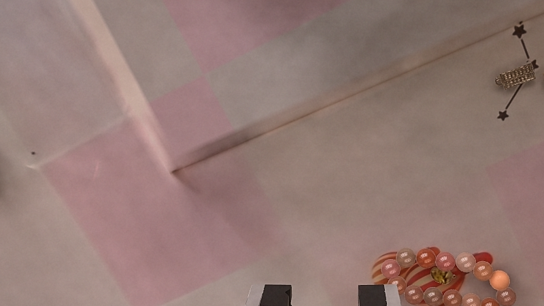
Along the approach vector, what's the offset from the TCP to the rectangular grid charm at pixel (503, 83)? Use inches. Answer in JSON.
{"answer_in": 2.9}
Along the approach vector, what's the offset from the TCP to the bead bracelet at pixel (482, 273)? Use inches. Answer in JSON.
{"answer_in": 2.7}
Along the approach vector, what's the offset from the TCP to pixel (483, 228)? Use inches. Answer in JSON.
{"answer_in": 3.1}
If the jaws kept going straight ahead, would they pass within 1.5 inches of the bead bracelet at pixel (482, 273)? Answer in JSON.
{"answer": false}
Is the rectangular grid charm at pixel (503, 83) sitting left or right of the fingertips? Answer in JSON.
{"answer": "right"}
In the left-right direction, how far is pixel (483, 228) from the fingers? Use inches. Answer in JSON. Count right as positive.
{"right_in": 3.2}
